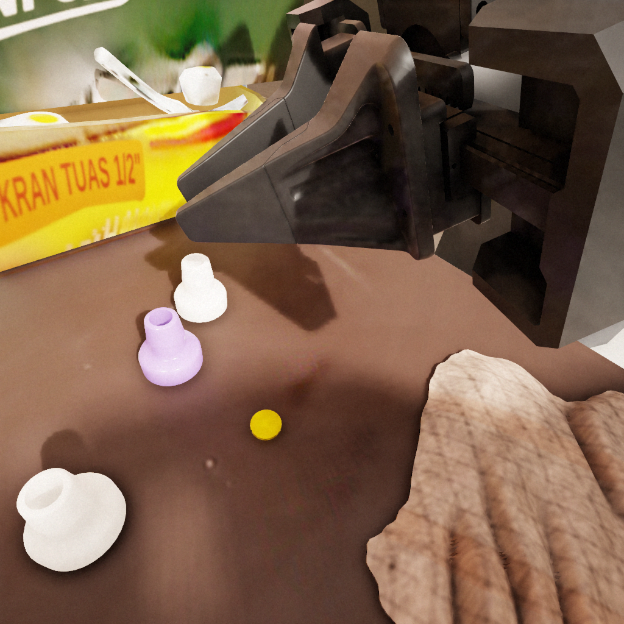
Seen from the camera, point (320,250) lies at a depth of 22.6 cm.
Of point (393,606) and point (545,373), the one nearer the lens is point (393,606).
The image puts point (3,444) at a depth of 12.5 cm.
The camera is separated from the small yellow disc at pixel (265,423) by 13.7 cm.
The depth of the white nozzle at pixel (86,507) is 9.9 cm.
